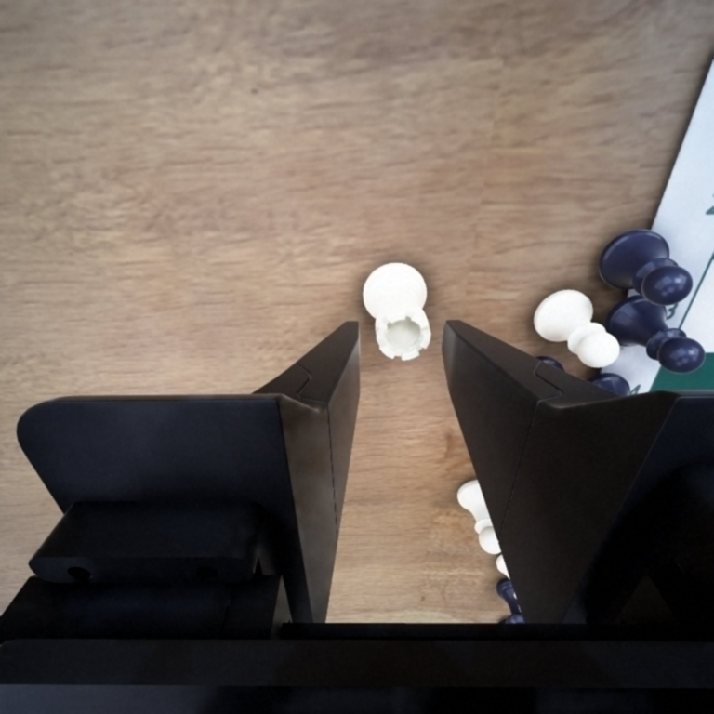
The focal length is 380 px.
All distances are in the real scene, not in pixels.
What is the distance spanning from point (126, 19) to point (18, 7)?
2.8cm

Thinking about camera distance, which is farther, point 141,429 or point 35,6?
point 35,6

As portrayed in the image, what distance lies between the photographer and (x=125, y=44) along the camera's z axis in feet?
0.349

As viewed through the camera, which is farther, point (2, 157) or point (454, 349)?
point (2, 157)

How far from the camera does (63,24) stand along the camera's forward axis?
0.342 ft

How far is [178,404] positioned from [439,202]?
11.5 centimetres

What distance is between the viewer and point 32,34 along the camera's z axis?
105 mm

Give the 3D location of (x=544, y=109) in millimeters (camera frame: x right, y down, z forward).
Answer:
(56, -73, 114)

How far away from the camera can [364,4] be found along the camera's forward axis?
0.334 ft

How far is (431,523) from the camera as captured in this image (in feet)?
0.708

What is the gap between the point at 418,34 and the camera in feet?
0.345

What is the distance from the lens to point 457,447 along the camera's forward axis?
18.5cm

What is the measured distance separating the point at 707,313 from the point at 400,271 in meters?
0.120

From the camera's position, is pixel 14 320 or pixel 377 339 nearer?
pixel 377 339

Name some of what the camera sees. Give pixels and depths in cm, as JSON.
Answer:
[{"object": "white chessman", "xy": [398, 298], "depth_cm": 12.2}, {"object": "black pawn", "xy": [662, 280], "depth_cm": 10.8}, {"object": "white pawn", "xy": [598, 344], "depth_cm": 11.9}]

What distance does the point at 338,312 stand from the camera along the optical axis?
148 mm

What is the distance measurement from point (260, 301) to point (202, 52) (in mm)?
75

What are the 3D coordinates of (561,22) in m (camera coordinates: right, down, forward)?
(0.055, -0.090, 0.104)
